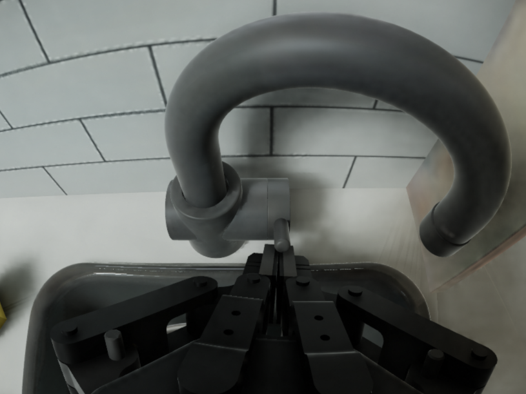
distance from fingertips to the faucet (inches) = 1.2
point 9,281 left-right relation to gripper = left
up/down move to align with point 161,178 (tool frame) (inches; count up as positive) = 1.4
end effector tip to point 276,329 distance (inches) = 3.4
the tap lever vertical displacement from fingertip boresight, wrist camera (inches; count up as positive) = 0.9
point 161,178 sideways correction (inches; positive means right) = -2.9
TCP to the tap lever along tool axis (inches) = 0.4
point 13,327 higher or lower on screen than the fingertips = lower
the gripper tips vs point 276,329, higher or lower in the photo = higher
